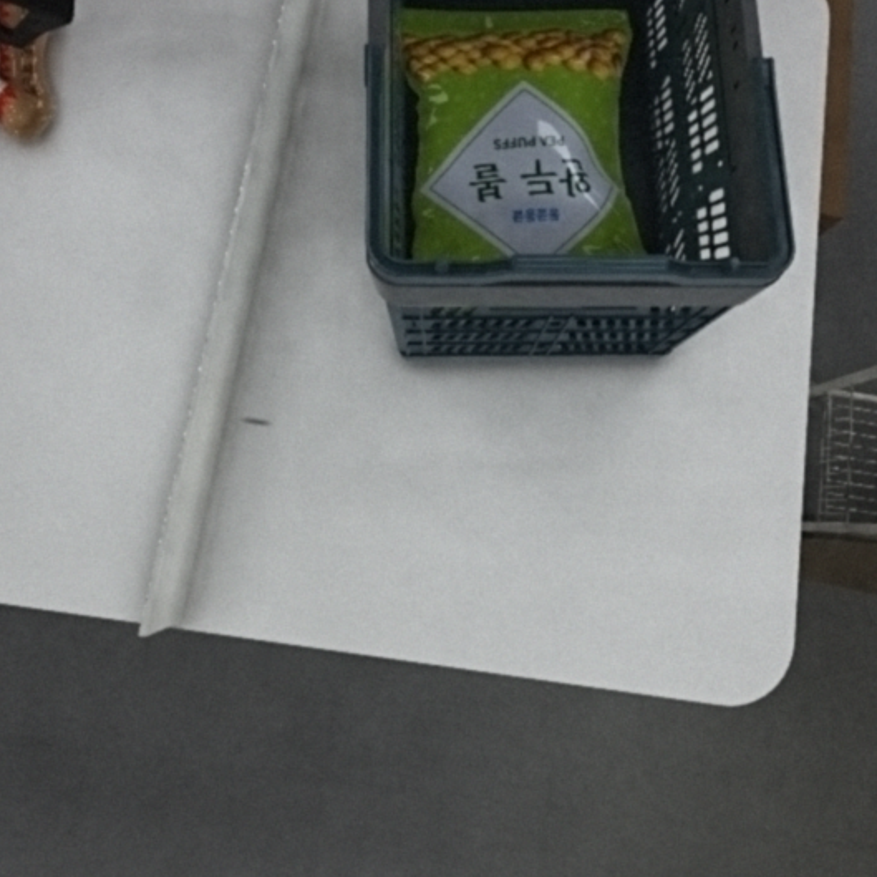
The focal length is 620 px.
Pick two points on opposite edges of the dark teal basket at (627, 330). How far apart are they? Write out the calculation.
Real size ≈ 20.5 cm
Edges: (366, 143), (782, 143)
Size in the image = 782 − 366 = 416 px
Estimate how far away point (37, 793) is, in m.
1.019
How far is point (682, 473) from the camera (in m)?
0.441
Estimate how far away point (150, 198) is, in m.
0.446
